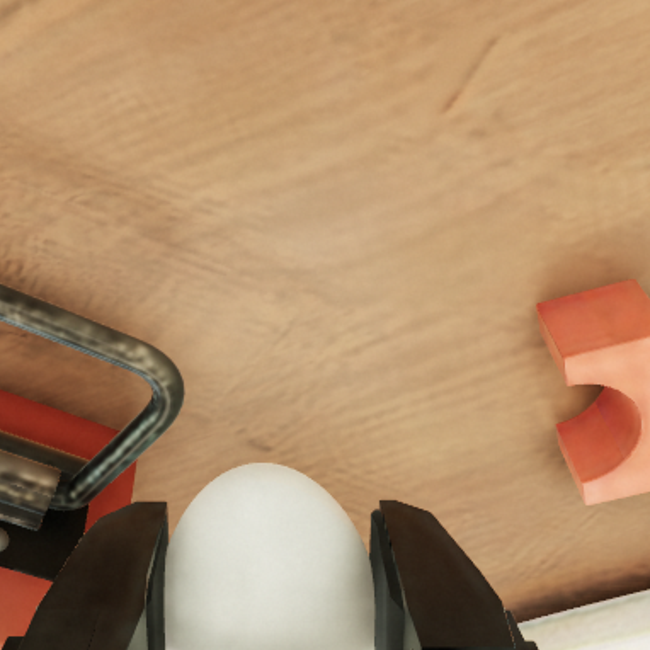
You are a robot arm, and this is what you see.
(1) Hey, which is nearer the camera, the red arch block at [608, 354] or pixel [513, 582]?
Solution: red arch block at [608, 354]
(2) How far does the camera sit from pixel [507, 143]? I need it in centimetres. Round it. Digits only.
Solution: 22
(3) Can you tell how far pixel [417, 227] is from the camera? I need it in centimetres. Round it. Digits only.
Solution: 24
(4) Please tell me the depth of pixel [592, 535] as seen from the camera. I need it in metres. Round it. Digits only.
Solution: 0.32
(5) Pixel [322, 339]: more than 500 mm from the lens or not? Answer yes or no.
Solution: No
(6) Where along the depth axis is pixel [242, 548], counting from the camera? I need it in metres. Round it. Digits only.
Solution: 0.14
